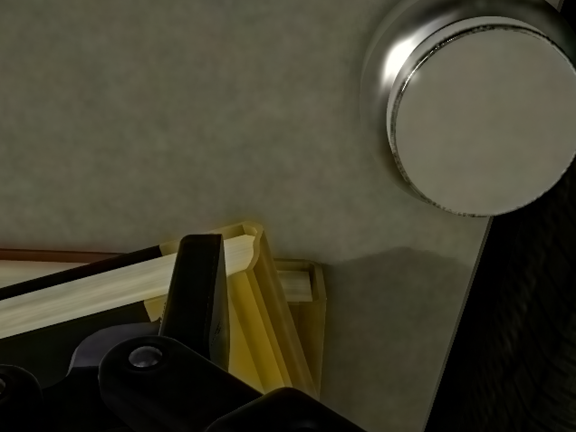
The separation between the fingertips and the round silver container measures 13.5 cm.
The separation between the fingertips and point x=321, y=79 measures 19.7 cm.
